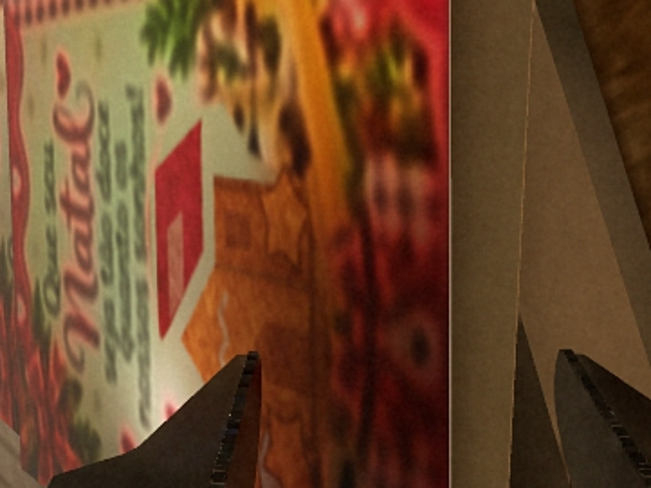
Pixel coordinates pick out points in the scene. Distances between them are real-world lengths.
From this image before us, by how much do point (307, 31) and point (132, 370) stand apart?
0.077 meters

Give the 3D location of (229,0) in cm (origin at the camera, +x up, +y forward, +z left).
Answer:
(3.3, 15.4, 1.3)

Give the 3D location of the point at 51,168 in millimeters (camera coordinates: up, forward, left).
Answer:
(15, 218, 53)

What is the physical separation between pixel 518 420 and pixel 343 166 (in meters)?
0.067

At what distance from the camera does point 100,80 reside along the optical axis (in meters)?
0.195

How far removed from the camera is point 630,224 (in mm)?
1180

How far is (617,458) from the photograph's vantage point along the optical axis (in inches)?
3.59

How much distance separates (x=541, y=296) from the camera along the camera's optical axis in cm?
18.3

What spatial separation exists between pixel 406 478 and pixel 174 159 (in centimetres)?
6.8

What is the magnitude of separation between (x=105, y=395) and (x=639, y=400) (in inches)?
4.79

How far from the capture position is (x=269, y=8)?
0.476 ft

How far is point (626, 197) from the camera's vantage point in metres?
1.191

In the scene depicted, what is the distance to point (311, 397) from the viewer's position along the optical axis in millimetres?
142

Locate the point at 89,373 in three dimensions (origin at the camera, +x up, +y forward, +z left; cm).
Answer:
(-2.4, 20.7, 4.3)

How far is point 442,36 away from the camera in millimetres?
116

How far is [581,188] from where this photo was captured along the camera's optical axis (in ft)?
0.643
